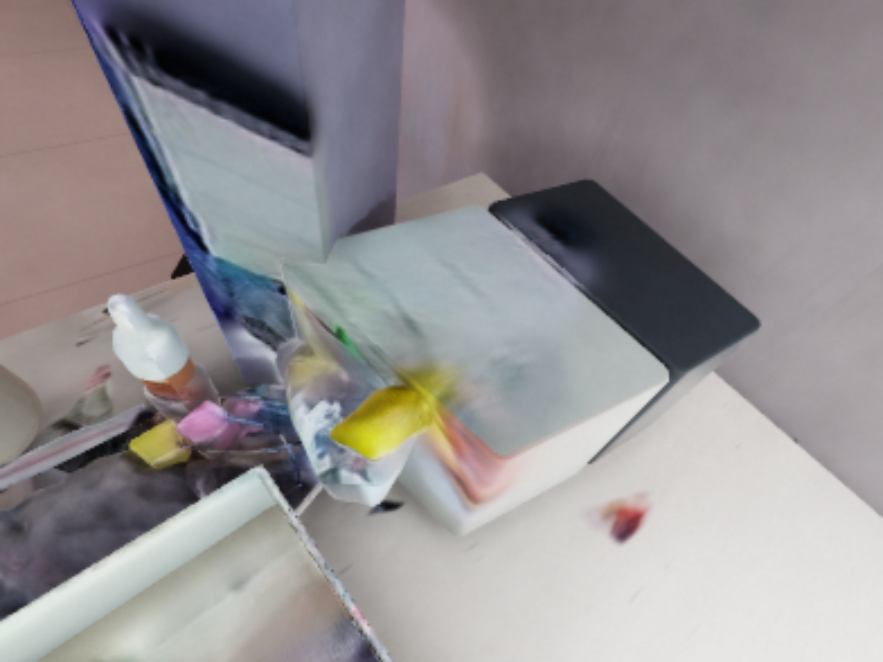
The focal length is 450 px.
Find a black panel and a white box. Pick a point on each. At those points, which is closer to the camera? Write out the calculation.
Black panel: at (559, 219), depth: about 14.9 cm
White box: at (447, 356), depth: about 11.2 cm
Comparison: 11.2 < 14.9
Closer: white box
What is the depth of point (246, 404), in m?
0.147
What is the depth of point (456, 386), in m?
0.108
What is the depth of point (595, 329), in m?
0.125
